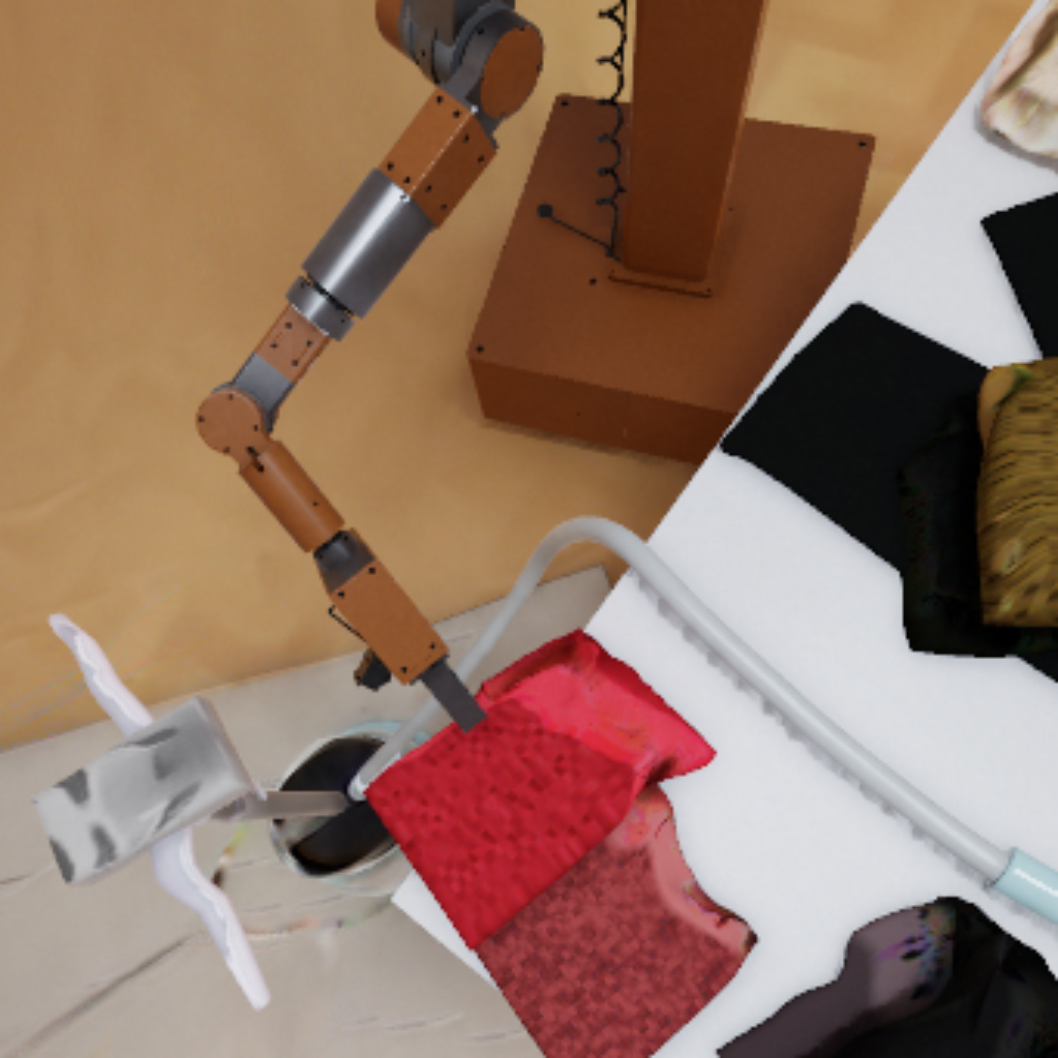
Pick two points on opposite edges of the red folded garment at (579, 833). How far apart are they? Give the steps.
Real span ≈ 30.0 cm
Edges: (479, 689), (701, 1007)
Apparent span = √((701 - 479)² + (1007 - 689)²) = 388 px
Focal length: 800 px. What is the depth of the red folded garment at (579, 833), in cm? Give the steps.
Distance = focal length · real span / apparent span = 800 · 30.0 / 388 = 61.9 cm
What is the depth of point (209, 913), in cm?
65.3
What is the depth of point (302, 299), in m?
0.572
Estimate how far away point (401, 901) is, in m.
0.675
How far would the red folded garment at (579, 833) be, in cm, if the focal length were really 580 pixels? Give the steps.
Distance = focal length · real span / apparent span = 580 · 30.0 / 388 = 44.8 cm
